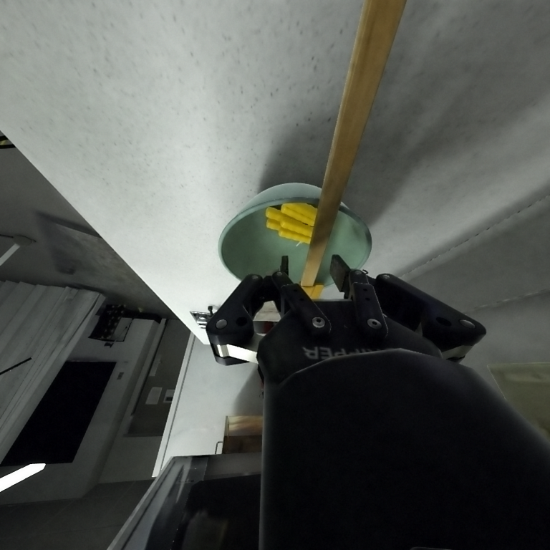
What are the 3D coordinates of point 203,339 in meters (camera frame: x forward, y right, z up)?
(1.254, -0.552, -0.497)

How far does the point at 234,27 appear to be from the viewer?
110 millimetres

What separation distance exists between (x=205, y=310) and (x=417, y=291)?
0.65 m

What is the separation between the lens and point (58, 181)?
0.675 feet

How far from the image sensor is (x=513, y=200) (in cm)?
20.8

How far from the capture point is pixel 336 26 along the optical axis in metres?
0.11

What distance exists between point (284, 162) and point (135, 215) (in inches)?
9.26

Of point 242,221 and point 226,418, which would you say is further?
point 226,418

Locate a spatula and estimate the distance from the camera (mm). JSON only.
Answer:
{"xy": [363, 61], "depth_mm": 63}

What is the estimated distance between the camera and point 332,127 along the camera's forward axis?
152mm

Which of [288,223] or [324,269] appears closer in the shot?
[288,223]

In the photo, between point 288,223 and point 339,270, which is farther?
point 288,223

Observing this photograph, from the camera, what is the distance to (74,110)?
0.485ft

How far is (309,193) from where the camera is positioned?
132mm

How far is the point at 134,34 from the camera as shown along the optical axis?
113 millimetres

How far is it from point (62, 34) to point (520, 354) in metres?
0.56

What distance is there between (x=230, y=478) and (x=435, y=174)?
1021mm

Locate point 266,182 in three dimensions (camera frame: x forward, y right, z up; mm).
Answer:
(199, -11, 112)
